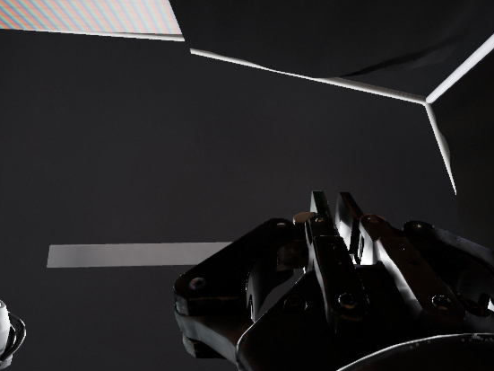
Measured at the fingertips, my distance to point x=1, y=333 is 306 millimetres.
